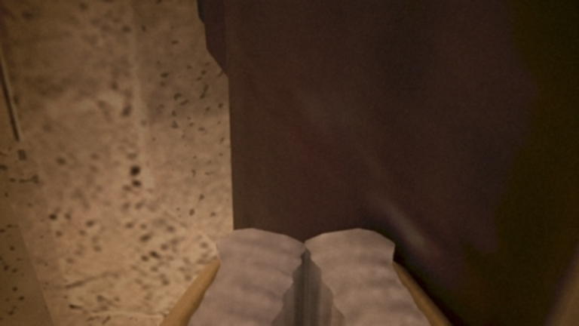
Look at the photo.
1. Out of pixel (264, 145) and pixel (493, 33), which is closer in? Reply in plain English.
That's pixel (493, 33).
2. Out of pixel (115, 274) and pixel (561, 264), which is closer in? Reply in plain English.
That's pixel (561, 264).
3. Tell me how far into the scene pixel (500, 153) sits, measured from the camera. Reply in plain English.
I'd estimate 3.2 inches.
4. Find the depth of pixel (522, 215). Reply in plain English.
The depth is 3.2 inches.
